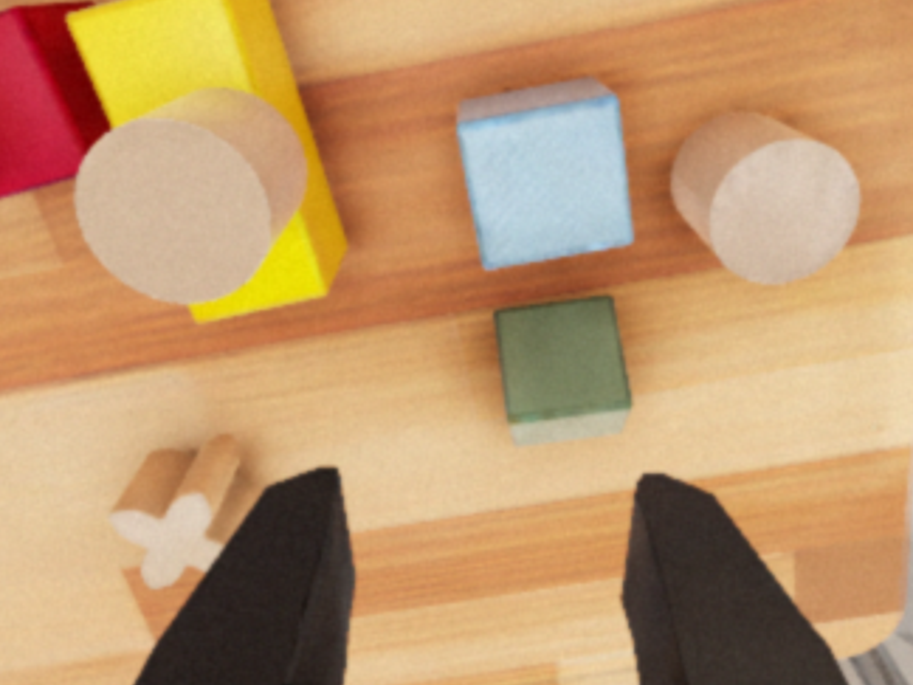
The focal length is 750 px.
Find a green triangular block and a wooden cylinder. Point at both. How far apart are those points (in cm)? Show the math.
Green triangular block: pixel (570, 350), depth ≈ 17.8 cm
Wooden cylinder: pixel (224, 210), depth ≈ 11.1 cm
Difference across the image ≈ 6.4 cm
Depth difference = 17.8 - 11.1 = 6.7 cm
Straight-line distance = √(difference across the image² + depth difference²) = √(6.4² + 6.7²) = 9.3 cm
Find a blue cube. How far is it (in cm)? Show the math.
Location: (525, 181)
Opposite edges: (532, 87), (563, 255)
Apparent span = √((563 - 532)² + (255 - 87)²) = 171 px
Actual span ≈ 3.5 cm
Depth = focal length · actual span / apparent span = 750 · 3.5 / 171 = 15.4 cm
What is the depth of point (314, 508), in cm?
10.2
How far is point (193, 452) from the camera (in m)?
0.199
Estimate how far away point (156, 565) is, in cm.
18.1
